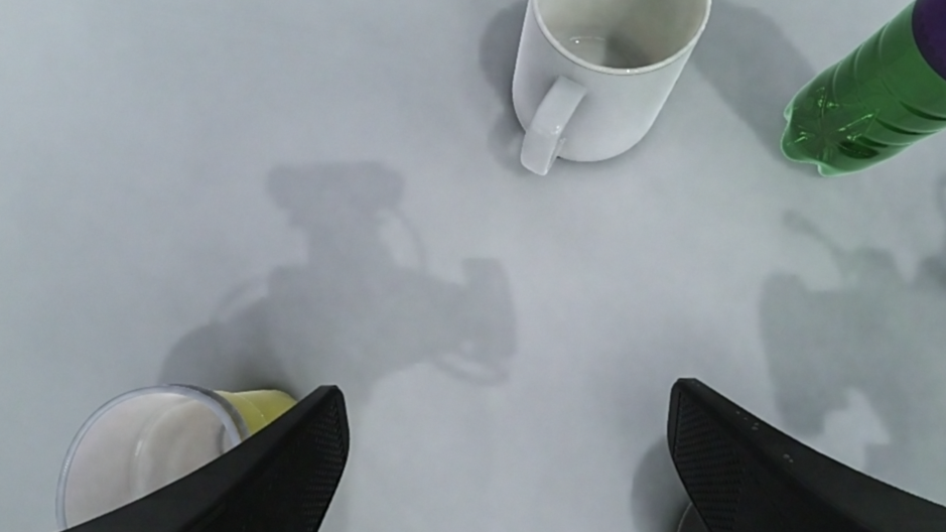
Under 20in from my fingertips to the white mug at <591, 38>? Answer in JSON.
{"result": true}

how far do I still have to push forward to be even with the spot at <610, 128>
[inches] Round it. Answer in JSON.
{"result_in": 6}

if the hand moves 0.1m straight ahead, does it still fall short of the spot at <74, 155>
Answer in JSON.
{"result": true}

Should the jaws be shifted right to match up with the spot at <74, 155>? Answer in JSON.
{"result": false}

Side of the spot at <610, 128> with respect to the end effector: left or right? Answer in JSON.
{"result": "right"}

